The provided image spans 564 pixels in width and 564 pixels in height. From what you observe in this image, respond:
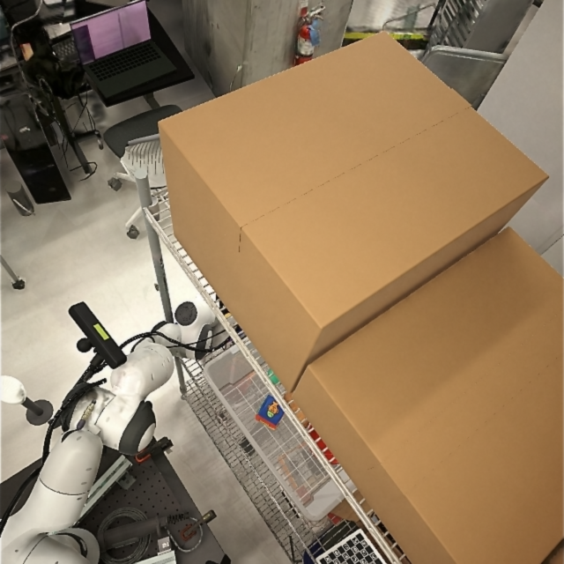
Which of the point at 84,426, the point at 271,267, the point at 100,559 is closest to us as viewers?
the point at 271,267

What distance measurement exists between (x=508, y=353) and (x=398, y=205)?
0.293 metres

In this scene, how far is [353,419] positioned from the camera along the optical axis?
0.677m

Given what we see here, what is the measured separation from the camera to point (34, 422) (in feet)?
7.256

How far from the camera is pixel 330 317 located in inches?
23.71

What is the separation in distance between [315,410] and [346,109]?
0.488 m

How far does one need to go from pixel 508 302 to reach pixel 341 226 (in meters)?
0.337

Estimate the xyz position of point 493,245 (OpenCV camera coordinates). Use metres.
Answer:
(0.373, -0.064, 0.850)

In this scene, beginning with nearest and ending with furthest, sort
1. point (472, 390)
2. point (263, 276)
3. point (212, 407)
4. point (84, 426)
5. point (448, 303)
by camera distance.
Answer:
point (263, 276), point (472, 390), point (448, 303), point (84, 426), point (212, 407)

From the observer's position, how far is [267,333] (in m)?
0.789

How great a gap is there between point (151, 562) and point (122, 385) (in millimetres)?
599

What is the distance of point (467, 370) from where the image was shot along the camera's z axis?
732 mm

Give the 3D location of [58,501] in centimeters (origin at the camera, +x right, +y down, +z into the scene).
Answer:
(-45.0, 44.3, 97.4)

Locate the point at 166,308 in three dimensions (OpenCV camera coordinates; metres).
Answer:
(-0.347, 0.081, 1.457)

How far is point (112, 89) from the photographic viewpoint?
2.297m

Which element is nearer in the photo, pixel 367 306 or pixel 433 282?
pixel 367 306

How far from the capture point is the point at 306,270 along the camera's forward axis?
630 mm

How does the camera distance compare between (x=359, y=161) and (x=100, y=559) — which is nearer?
(x=359, y=161)

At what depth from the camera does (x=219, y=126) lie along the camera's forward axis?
73.0 cm

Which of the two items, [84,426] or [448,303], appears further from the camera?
[84,426]

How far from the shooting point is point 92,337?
108.7 cm

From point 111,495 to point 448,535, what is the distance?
1140 millimetres

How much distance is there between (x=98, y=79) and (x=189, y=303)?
151.3cm
